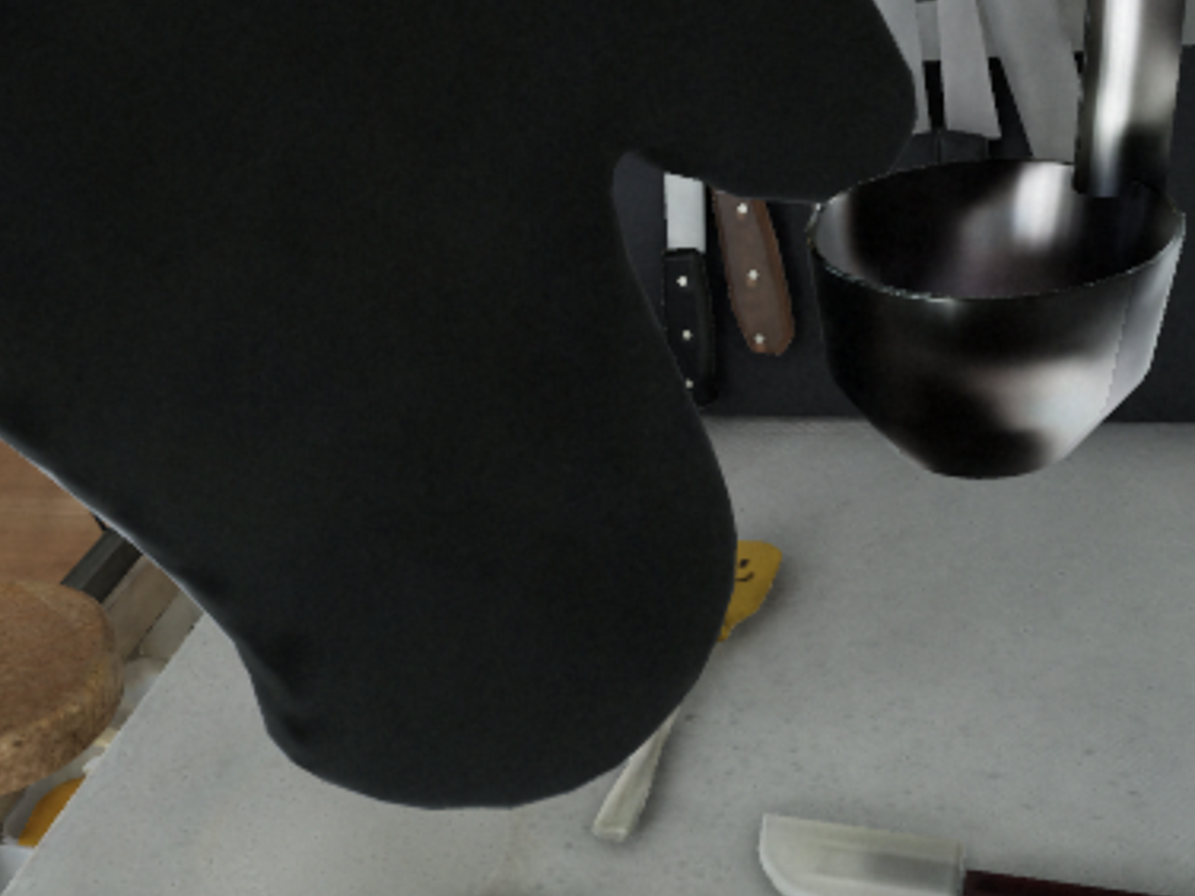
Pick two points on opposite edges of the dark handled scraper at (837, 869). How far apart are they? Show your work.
Real size: about 8.5 cm
Endpoints: (759, 858), (959, 886)
Size in the image = sqrt((959 - 759)^2 + (886 - 858)^2) = 202 px
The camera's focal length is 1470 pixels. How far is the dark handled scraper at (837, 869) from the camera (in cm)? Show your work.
Depth = focal length * real size / size in the image = 1470 * 8.5 / 202 = 61.9 cm
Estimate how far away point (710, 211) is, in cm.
93.9
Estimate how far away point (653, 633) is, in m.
0.291
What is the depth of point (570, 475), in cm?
26.0
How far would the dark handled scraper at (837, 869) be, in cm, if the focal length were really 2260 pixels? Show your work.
Depth = focal length * real size / size in the image = 2260 * 8.5 / 202 = 95.1 cm
